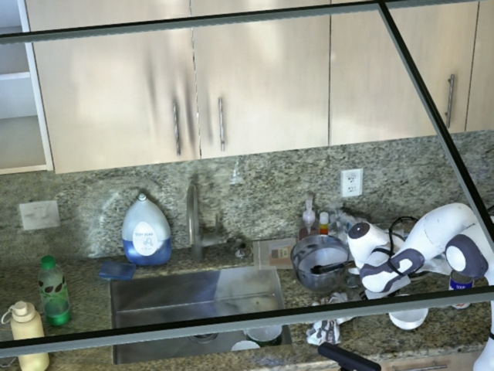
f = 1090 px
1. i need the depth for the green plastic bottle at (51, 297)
3.39 m
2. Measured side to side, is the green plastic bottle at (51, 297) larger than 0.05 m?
Yes
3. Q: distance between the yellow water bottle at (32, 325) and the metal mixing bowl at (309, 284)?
0.88 m
